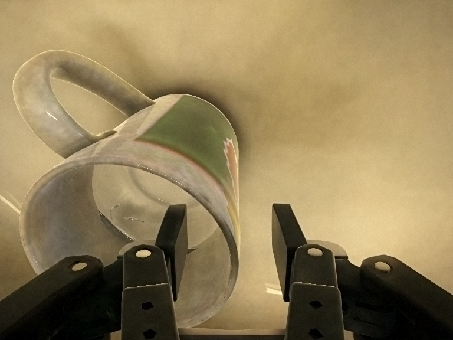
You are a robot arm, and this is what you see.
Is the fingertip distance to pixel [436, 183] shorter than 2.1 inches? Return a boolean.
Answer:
False
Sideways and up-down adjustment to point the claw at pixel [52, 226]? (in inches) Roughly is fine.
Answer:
3 inches left, 0 inches down.
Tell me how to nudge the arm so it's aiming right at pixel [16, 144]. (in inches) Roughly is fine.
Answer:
6 inches left, 0 inches up.
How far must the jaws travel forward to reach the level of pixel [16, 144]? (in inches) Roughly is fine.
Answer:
4 inches.
